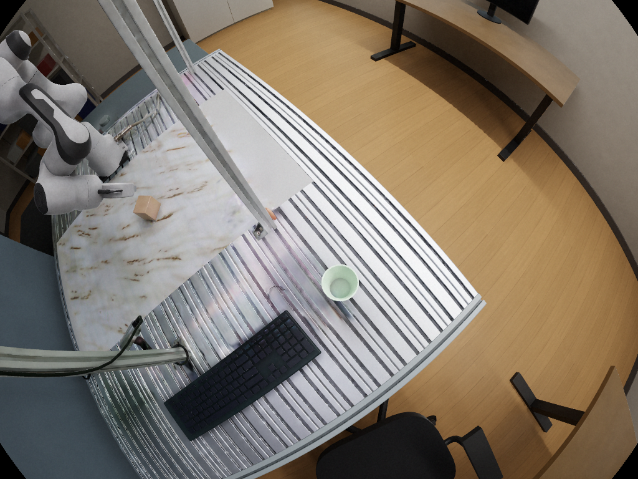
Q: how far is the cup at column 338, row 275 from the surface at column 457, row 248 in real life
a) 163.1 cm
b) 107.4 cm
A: b)
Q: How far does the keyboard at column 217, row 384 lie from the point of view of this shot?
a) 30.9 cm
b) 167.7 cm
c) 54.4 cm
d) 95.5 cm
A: c)
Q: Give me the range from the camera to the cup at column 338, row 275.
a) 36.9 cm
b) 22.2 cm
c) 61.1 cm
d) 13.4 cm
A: c)
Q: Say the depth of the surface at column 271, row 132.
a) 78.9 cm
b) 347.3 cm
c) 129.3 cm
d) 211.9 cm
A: a)
